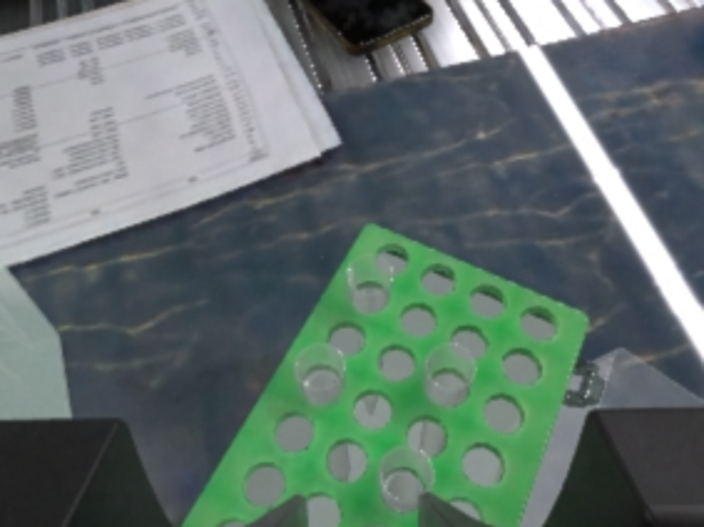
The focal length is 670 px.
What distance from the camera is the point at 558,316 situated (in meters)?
0.219

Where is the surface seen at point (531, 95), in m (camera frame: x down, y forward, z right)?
(-0.119, 0.456, 0.127)

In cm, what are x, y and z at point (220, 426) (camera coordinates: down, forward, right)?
(8.1, 34.7, -6.6)

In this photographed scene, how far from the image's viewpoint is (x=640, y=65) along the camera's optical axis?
46.8 centimetres

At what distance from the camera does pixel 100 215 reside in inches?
16.11

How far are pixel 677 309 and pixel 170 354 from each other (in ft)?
0.923

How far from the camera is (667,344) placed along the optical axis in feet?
1.181

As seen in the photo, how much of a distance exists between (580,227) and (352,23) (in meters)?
0.227

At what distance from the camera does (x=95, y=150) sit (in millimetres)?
436

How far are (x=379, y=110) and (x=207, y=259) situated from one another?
158 millimetres

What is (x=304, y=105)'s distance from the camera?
45.0cm

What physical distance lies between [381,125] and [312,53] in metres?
0.101

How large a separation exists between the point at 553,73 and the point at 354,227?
19.4 cm

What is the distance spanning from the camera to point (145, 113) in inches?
17.78

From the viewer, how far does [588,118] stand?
0.444 m

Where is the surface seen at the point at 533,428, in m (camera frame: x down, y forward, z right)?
(0.048, 0.201, 0.054)

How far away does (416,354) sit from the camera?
21.3 centimetres
